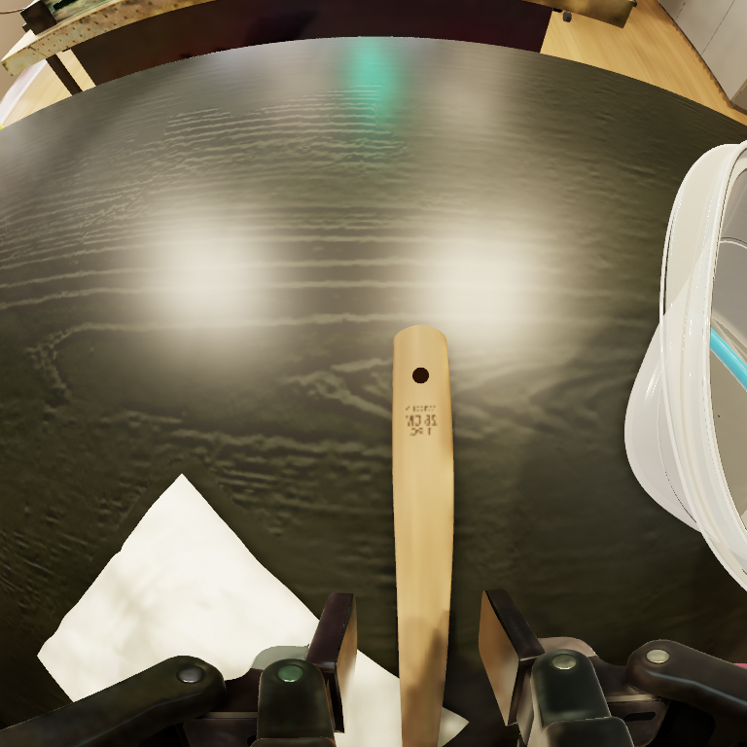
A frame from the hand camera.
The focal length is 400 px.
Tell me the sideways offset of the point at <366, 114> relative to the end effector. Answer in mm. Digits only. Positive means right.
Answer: -22
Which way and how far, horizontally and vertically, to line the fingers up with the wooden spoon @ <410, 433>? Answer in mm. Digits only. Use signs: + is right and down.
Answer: +0, -53
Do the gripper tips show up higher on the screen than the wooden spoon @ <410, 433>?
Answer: no
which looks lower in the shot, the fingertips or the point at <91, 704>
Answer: the point at <91, 704>
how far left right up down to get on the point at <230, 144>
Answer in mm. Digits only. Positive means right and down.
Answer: -98, -205
